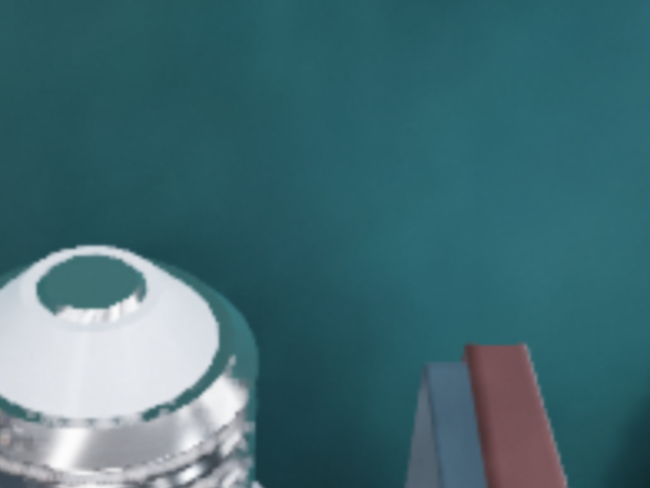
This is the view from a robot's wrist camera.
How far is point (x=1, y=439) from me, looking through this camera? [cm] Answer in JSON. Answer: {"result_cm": 12.1}
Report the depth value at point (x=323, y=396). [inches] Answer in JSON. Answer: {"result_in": 7.3}
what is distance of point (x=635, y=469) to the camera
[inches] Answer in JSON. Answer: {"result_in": 8.3}
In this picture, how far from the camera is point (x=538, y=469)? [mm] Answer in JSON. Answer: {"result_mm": 116}
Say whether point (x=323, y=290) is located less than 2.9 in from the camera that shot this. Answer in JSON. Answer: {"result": false}
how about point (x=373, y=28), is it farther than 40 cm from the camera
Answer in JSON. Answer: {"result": false}
